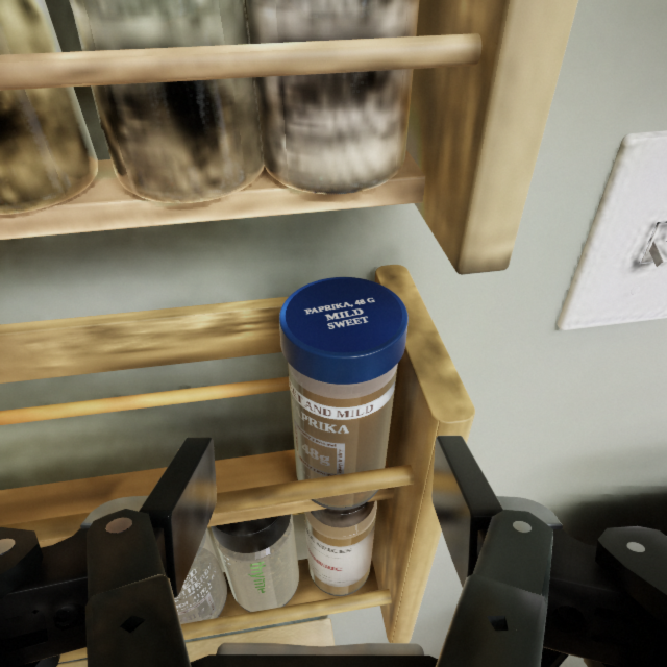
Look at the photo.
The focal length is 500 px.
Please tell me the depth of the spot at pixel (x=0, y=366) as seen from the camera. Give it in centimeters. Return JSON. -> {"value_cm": 23.7}
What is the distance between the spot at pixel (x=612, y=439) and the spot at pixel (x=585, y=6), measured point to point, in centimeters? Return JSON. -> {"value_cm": 30.7}
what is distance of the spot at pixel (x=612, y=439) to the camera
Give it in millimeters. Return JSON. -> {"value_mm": 383}
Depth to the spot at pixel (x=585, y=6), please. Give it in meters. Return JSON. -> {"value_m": 0.183}
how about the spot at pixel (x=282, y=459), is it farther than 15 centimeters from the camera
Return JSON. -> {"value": true}
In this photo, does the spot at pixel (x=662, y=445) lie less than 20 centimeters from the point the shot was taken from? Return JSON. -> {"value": false}
